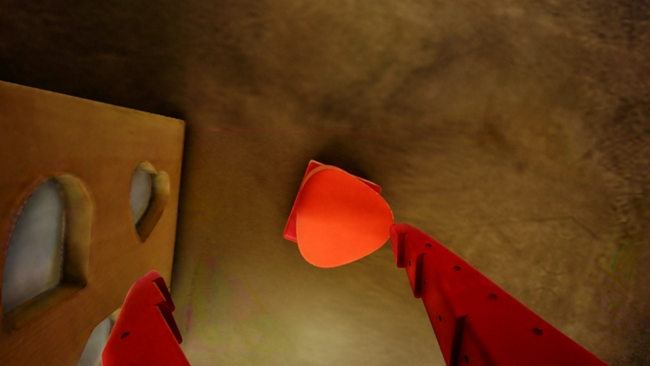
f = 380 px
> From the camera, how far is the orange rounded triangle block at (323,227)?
about 14.0 cm
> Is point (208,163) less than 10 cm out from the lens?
no
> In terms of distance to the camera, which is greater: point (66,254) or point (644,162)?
point (644,162)
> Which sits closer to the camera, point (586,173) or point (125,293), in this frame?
point (125,293)
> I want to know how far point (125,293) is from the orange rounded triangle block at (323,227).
about 8.8 cm
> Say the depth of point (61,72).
about 20.2 cm
